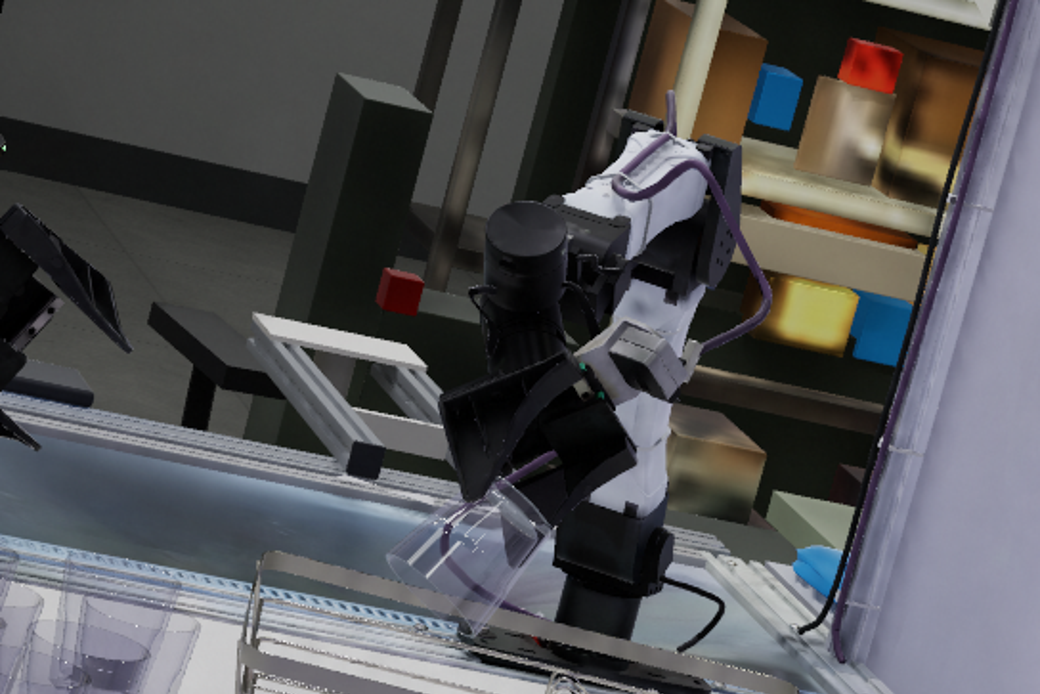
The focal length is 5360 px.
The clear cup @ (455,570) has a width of seven centimetres.
